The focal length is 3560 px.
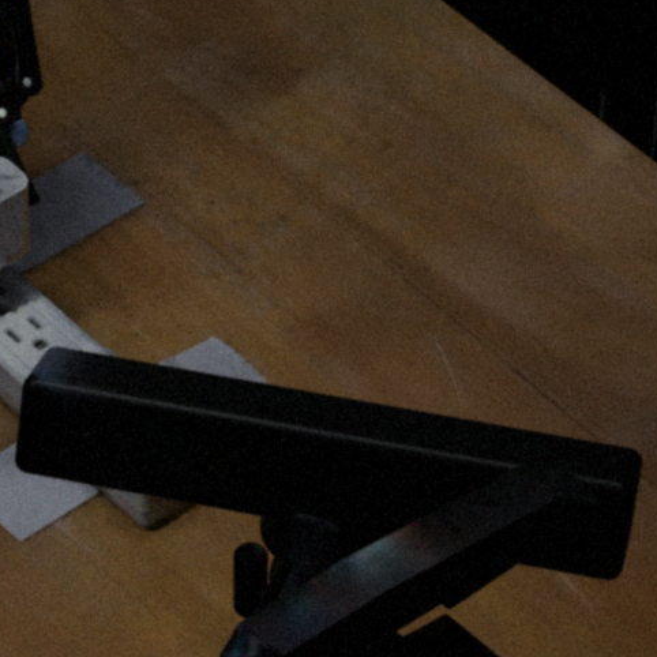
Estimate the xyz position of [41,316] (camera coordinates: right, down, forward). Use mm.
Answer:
(-132, -5, 1630)

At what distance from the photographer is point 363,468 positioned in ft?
3.248

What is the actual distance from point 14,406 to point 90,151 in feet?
0.595

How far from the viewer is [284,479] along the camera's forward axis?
3.265ft

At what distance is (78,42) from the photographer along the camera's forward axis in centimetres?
180.7

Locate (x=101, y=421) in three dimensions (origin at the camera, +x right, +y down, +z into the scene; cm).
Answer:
(-6.4, 2.6, 100.0)

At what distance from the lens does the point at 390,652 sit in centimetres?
92.7

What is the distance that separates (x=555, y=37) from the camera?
1.896 meters

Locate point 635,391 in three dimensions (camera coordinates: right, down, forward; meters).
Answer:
(0.142, 0.029, 1.650)

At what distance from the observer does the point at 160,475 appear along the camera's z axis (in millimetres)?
1002

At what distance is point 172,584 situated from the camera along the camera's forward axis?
1.558 meters

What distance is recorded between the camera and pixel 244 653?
89.0 centimetres

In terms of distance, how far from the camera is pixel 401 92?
5.870ft
